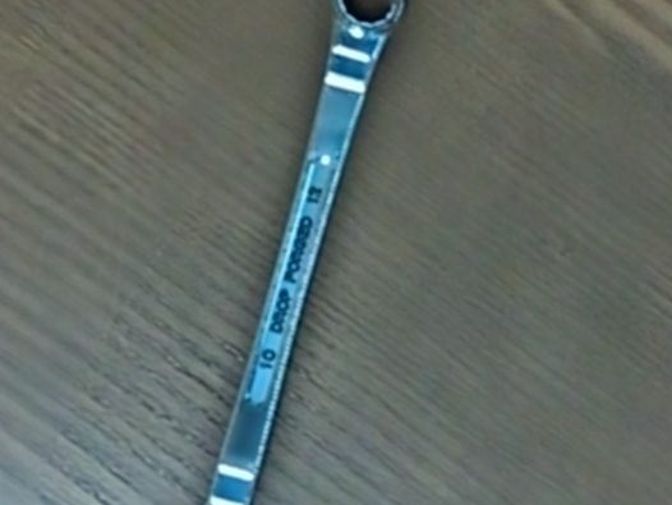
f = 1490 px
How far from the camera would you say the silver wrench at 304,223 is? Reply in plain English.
I'd estimate 38.6 cm.

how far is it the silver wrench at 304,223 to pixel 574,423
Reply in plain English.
It's about 8.8 cm.

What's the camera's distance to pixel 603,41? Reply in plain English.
40.6 cm or so.

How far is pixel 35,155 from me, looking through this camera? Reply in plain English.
Roughly 39.5 cm.

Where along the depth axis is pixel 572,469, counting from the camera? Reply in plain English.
Its depth is about 38.6 cm.

